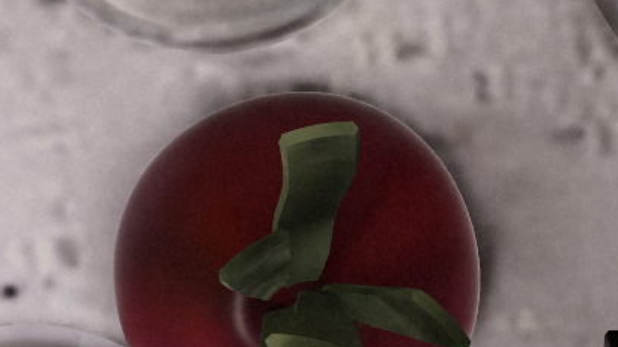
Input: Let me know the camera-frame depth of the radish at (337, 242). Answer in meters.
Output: 0.176 meters
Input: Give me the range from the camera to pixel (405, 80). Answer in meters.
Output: 0.193 meters
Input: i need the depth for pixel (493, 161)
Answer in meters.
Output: 0.194 meters
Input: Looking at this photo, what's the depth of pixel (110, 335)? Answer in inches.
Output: 7.8 inches
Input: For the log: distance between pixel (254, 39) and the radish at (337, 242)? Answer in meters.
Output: 0.031 meters
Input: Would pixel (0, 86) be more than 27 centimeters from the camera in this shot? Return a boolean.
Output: false
